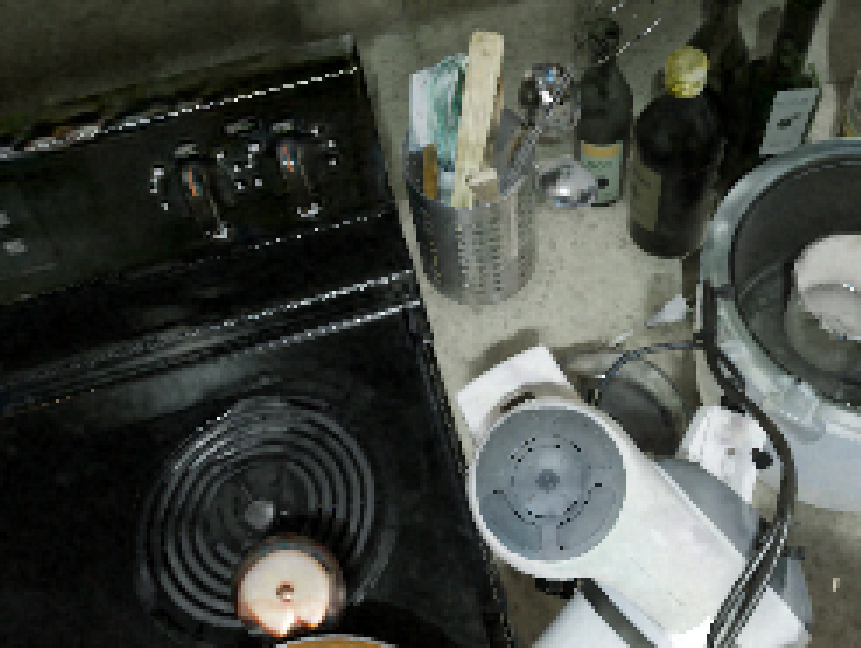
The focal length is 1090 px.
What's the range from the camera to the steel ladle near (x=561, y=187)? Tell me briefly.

From the viewpoint of this photo, the steel ladle near (x=561, y=187) is 92.2 cm away.

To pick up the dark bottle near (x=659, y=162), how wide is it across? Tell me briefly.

The dark bottle near (x=659, y=162) has a width of 7.7 cm.

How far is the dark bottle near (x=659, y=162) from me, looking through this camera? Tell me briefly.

In camera coordinates, the dark bottle near (x=659, y=162) has a depth of 96.0 cm.

